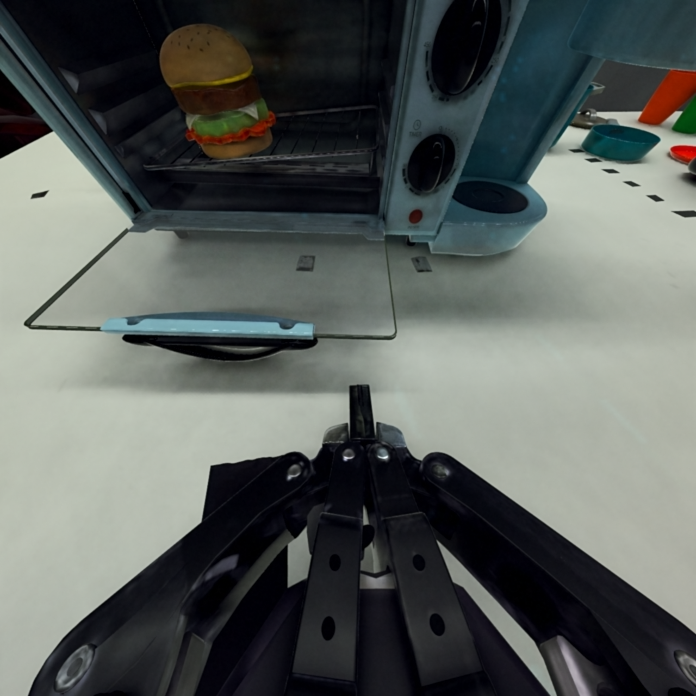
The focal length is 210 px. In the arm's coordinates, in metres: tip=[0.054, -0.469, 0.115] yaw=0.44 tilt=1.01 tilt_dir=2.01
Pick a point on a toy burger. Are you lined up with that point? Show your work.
Toy burger: pixel (221, 94)
Spot straight below the gripper: (356, 414)
Gap right in the picture: about -0.104 m
Gap up in the picture: about 0.207 m
Picture right, in the arm's axes = (cos(yaw), sin(yaw)) = (cos(0.44), sin(0.44)) = (0.905, 0.426)
Picture up, in the arm's axes = (-sin(yaw), cos(yaw)) = (-0.426, 0.905)
Move = gap right * picture right + gap up * picture up = -0.104 * (0.905, 0.426) + 0.207 * (-0.426, 0.905) = (-0.182, 0.143) m
Target = tip + move = (0.054, -0.469) + (-0.182, 0.143) = (-0.128, -0.326) m
Distance to move = sqrt((-0.182)^2 + 0.143^2) = 0.231 m
Lined up (within 0.02 m)? 0.231 >= 0.02, so no
